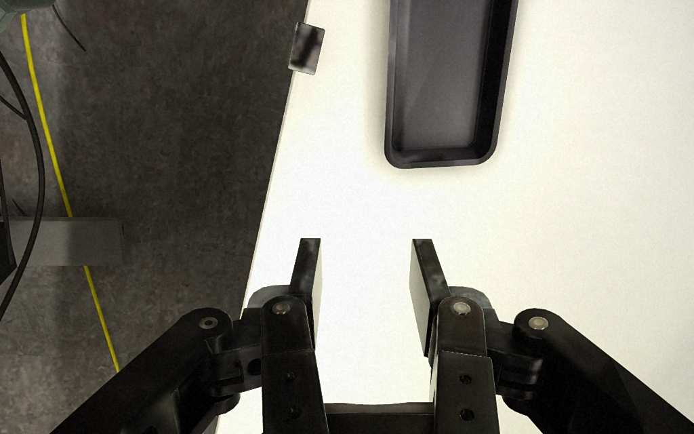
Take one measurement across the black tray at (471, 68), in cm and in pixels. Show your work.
True span ≈ 11.9 cm
Opposite edges: (387, 81), (505, 86)
Span in pixels = √((505 - 387)² + (86 - 81)²) = 118 px
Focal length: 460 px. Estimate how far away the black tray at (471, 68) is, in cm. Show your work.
Distance = focal length × true span / span in pixels = 460 × 11.9 / 118 = 46.4 cm
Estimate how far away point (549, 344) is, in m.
0.11
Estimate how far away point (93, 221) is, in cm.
117.6
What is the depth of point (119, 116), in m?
1.17
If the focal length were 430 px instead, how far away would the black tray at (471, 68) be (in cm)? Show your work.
Distance = focal length × true span / span in pixels = 430 × 11.9 / 118 = 43.4 cm
